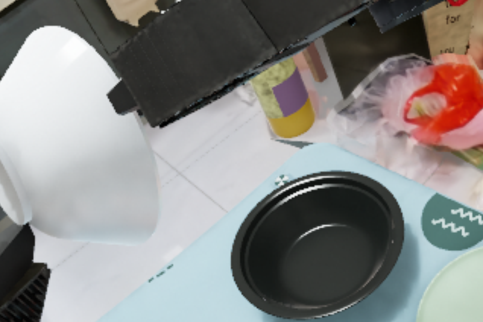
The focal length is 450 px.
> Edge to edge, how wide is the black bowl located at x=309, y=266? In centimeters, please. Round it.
16
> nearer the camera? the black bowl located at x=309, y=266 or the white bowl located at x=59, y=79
white bowl
